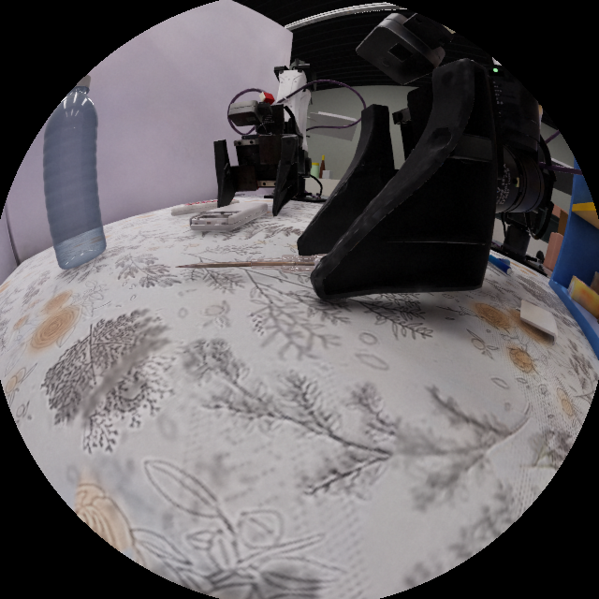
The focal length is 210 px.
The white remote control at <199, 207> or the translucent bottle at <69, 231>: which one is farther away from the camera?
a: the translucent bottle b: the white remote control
b: the white remote control
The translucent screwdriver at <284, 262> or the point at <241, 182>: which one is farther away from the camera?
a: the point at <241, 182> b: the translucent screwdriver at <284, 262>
a: the point at <241, 182>
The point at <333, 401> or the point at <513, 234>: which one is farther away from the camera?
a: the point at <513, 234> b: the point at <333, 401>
a: the point at <513, 234>
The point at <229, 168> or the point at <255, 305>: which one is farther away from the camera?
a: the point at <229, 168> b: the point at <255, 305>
a: the point at <229, 168>
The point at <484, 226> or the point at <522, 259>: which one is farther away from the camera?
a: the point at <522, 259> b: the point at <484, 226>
a: the point at <522, 259>
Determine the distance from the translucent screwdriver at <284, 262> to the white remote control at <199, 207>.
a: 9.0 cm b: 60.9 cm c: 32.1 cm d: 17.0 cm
c: 32.1 cm
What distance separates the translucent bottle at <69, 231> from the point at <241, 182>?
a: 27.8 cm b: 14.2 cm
a: 27.8 cm
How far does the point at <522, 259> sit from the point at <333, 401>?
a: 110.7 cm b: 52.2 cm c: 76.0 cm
b: 52.2 cm
